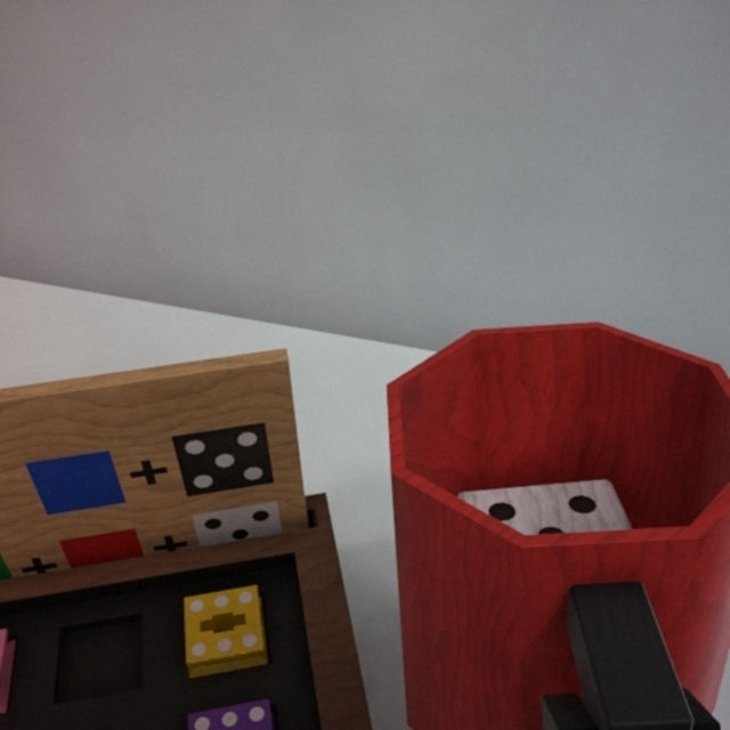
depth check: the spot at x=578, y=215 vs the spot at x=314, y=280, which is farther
spot at x=314, y=280

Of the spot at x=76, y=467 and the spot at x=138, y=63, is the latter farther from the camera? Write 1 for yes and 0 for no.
1

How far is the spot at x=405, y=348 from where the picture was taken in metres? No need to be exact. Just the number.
0.52

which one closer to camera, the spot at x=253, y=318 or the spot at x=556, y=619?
spot at x=556, y=619

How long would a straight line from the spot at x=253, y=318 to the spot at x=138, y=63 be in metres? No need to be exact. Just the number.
0.17

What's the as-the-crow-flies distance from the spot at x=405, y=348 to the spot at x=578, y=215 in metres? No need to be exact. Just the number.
0.14

